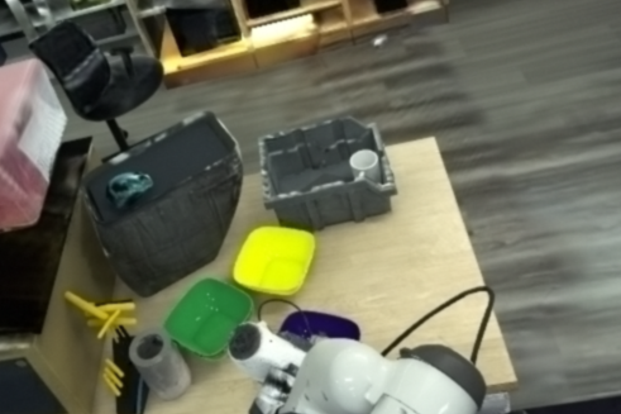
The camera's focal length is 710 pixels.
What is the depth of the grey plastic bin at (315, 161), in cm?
198.3
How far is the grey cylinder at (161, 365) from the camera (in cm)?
174.3
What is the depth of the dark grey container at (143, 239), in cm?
188.3
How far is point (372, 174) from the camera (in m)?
2.006
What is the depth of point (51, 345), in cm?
164.9
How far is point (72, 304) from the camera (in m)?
1.797
